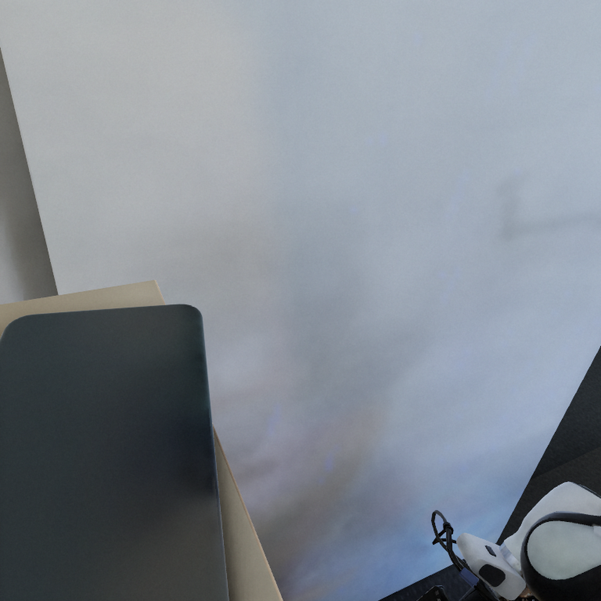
Hey, which is nearer the camera, point [178, 160] or point [136, 322]?

point [136, 322]

dist point [136, 322] to point [166, 553]?

9.3 cm

the depth at point [8, 258]?

57.4 cm

What's the camera's distance to point [166, 553]?

11.3 cm

whats closer to the camera point [193, 275] or point [172, 476]

point [172, 476]

Quick one: depth of point [66, 552]?

11.2 cm

Let me check the distance from point [178, 160] to point [172, 476].

47.3 cm

